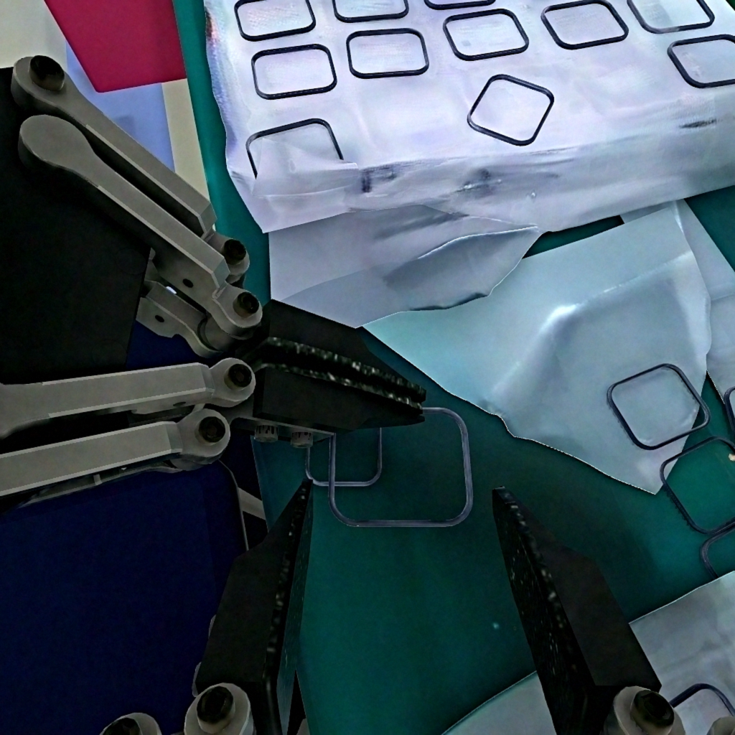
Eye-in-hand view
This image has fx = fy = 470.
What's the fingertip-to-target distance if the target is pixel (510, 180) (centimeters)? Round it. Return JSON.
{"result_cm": 19}

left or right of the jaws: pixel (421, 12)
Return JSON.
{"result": "right"}

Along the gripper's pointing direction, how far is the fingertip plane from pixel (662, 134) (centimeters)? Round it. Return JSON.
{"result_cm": 18}

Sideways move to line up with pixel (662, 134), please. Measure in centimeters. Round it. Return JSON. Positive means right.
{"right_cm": 15}

